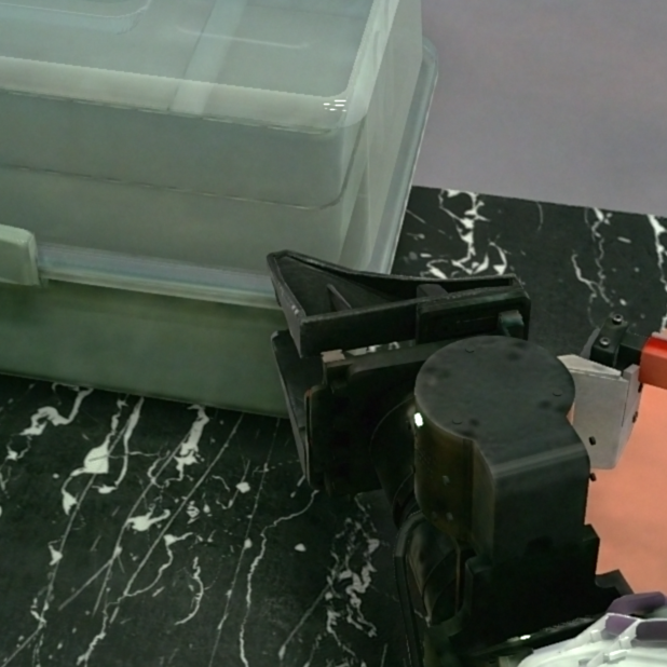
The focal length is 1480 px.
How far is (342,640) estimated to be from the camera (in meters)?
0.72

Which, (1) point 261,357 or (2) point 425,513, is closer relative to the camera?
(2) point 425,513

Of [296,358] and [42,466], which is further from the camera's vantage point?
[42,466]

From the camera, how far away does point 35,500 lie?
0.78m

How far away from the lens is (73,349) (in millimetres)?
799

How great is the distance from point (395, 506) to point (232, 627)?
15.8 centimetres

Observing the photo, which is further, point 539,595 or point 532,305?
point 532,305

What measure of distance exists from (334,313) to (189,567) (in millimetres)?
188

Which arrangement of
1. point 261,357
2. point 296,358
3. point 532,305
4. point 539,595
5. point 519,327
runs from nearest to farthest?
point 539,595, point 519,327, point 296,358, point 261,357, point 532,305

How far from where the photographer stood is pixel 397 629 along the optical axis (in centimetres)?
72.4

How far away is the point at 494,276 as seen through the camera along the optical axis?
0.65 metres

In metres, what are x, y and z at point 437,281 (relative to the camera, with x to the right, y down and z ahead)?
(0.046, -0.023, 0.654)

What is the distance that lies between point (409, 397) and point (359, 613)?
15.6 centimetres

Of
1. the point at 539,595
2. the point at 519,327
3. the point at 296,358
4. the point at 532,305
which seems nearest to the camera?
the point at 539,595

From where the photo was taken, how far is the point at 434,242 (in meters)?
0.91

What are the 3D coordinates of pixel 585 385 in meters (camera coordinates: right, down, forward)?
(0.110, 0.023, 0.647)

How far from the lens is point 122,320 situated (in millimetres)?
772

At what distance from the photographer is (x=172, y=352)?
2.574 ft

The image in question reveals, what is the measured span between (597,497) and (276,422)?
0.18 m

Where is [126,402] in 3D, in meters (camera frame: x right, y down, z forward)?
(-0.115, 0.038, 0.823)

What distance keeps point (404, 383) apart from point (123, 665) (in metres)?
0.21

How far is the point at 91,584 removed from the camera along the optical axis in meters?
0.74

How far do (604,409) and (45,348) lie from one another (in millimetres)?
314
